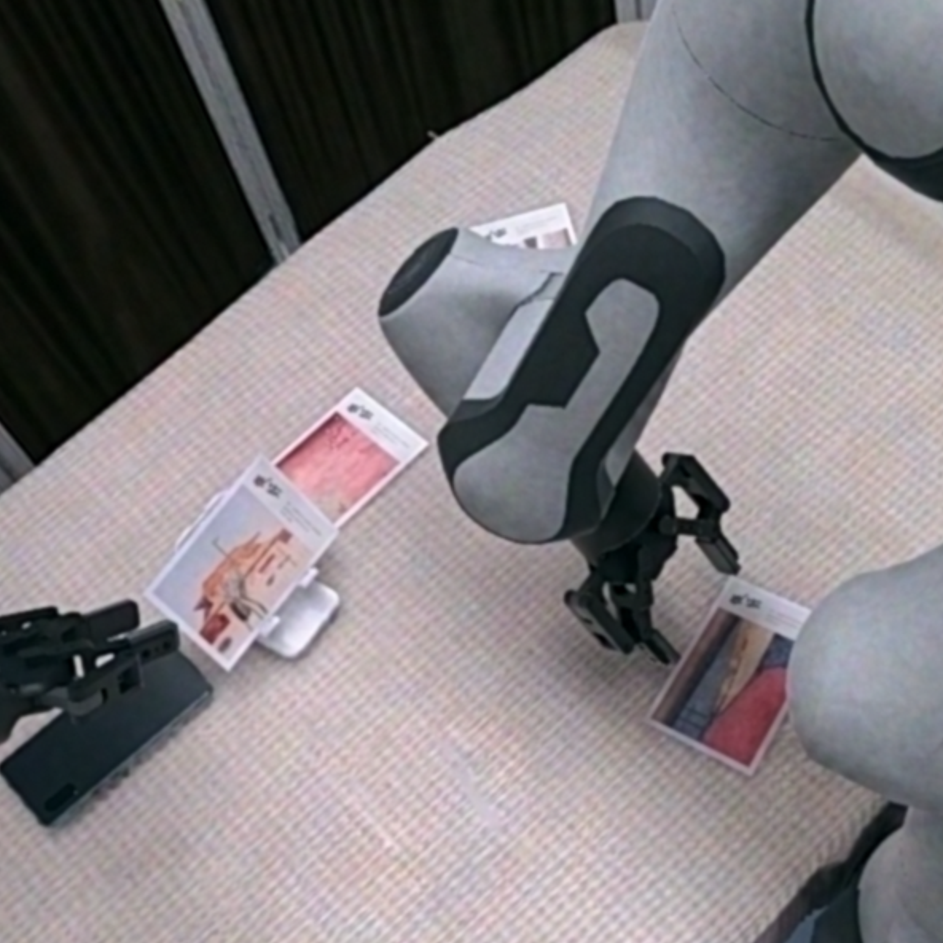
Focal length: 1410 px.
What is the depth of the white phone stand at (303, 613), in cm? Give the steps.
Physical size ~ 6.6 cm
Endpoints: (273, 651), (325, 586)
Apparent size = sqrt((325 - 273)**2 + (651 - 586)**2) = 83 px
Depth = focal length * physical size / apparent size = 1410 * 6.6 / 83 = 112.1 cm
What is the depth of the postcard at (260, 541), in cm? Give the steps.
Physical size ~ 14.0 cm
Endpoints: (184, 633), (302, 492)
Apparent size = sqrt((302 - 184)**2 + (633 - 492)**2) = 184 px
Depth = focal length * physical size / apparent size = 1410 * 14.0 / 184 = 107.3 cm
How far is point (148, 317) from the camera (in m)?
1.88
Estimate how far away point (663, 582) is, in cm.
110.0
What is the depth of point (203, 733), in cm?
108.4
